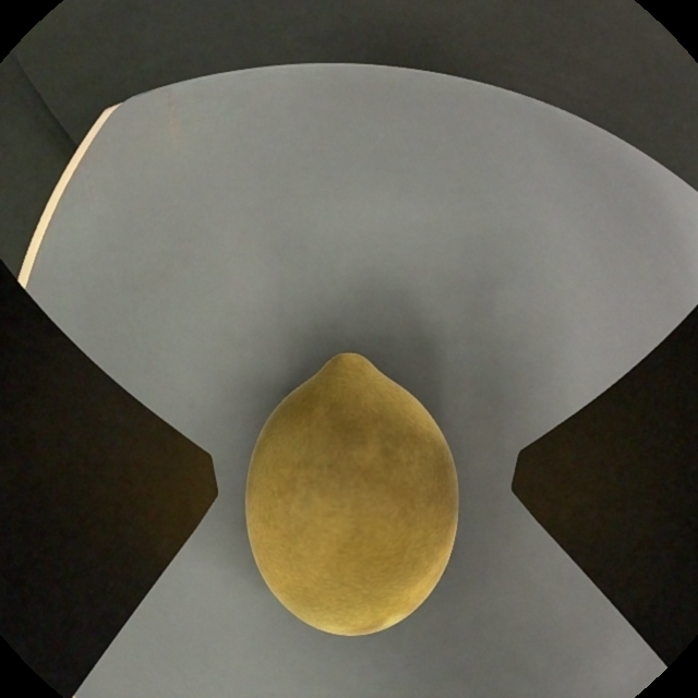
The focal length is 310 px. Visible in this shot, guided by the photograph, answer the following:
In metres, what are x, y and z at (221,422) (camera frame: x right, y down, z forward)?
(-0.053, 0.031, 0.120)

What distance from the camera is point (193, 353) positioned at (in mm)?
125

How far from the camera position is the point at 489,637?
97mm

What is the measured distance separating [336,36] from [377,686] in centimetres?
59.9

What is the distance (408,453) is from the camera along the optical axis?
0.065m

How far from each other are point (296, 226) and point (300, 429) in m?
0.104

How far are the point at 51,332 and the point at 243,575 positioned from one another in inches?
5.16

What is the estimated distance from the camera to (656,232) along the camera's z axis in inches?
5.75

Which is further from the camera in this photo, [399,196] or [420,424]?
[399,196]

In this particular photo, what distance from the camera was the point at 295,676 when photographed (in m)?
0.093

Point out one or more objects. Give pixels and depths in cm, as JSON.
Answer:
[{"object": "yellow lemon", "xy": [383, 518], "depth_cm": 5.6}]

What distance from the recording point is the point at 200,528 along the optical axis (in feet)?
0.361

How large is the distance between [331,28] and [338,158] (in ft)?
1.035

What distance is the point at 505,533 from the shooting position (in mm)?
110

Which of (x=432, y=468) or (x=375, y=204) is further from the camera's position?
(x=375, y=204)

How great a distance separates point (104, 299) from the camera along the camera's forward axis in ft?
0.430

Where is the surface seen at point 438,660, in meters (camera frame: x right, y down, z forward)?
(0.045, 0.156, 0.095)

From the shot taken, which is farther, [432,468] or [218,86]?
[218,86]
